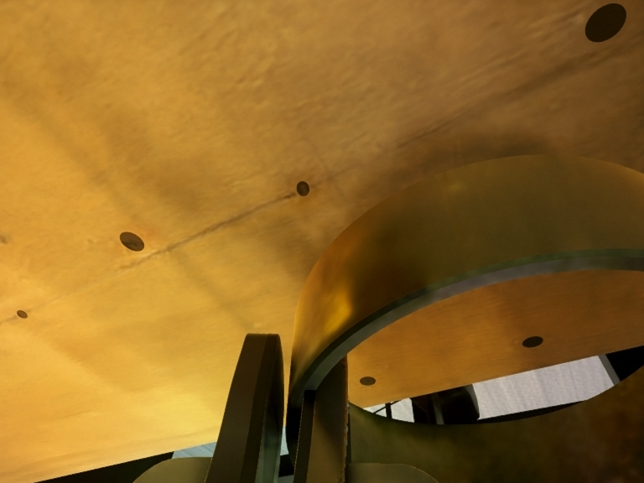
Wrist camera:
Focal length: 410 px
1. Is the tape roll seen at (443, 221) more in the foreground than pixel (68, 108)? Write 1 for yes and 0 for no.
1
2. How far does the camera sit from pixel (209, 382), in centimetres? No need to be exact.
22 cm
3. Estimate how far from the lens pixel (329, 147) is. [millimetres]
126 mm
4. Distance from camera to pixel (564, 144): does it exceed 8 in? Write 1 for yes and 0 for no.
0
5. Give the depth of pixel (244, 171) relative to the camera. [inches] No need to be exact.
5 in
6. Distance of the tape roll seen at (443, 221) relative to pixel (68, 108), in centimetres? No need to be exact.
12 cm
